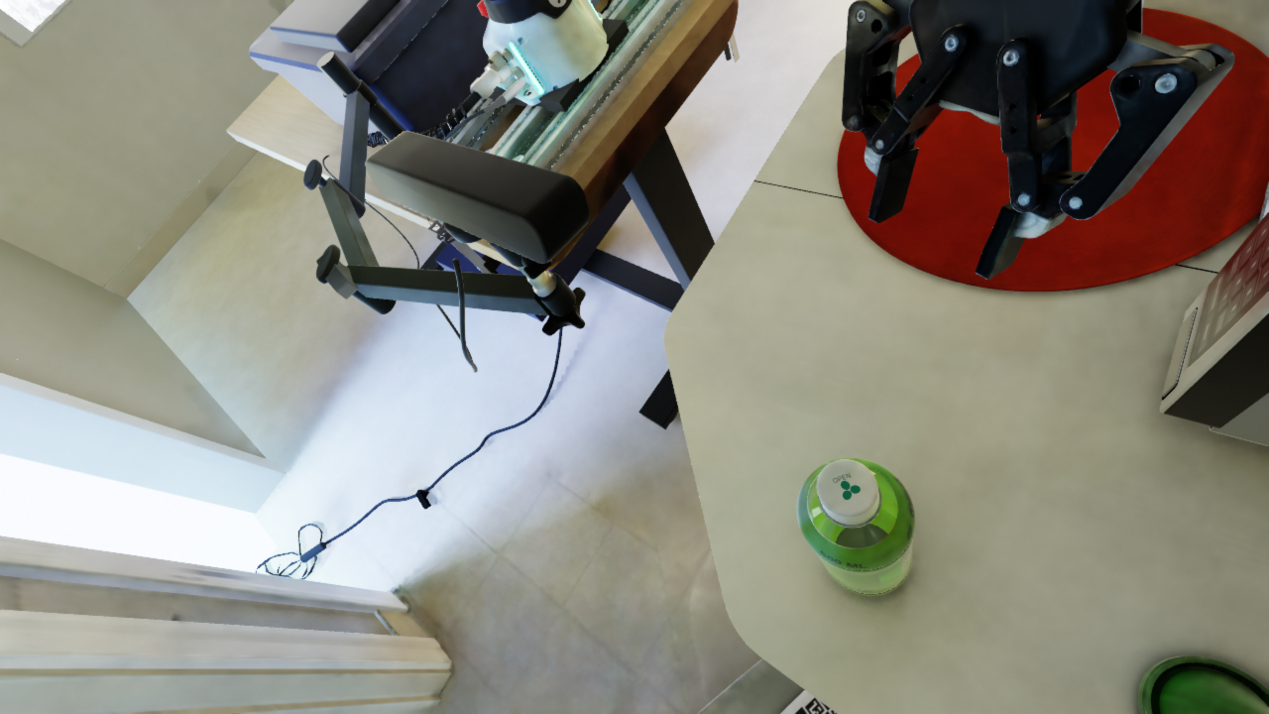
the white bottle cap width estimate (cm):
2.9
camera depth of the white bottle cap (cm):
28.3
